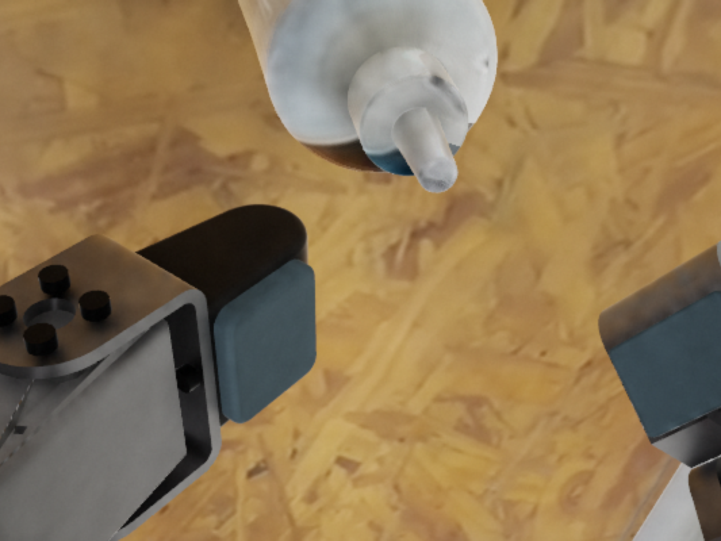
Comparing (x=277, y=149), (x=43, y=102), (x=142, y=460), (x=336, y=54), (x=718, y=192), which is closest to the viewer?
(x=142, y=460)

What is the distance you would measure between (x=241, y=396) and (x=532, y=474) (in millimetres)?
286

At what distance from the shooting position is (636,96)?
1.055 ft

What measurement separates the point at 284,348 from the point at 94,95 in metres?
0.168

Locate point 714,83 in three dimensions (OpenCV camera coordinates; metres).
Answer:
(0.118, -0.062, 0.324)

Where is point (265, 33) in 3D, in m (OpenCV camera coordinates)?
(-0.020, -0.051, 0.211)

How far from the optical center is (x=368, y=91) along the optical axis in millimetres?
184

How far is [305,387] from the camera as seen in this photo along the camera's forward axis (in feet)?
1.182

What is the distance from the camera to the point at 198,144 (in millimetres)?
302

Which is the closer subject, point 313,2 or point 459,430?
point 313,2

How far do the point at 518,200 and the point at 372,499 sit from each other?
5.55 inches

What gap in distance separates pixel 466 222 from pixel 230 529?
0.158 meters

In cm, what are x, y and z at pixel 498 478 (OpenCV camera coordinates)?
(5.7, 8.6, 40.4)

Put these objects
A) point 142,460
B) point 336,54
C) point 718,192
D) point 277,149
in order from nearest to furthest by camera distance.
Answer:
point 142,460
point 336,54
point 277,149
point 718,192

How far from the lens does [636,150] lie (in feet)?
1.091

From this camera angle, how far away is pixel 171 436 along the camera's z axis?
14.0cm

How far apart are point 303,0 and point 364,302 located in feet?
0.529

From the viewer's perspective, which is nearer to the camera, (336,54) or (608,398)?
(336,54)

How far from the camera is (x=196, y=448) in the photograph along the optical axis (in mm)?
149

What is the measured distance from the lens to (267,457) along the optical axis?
14.77 inches

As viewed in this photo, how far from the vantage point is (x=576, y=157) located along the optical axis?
0.330 metres

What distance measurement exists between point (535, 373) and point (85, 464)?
0.275 metres
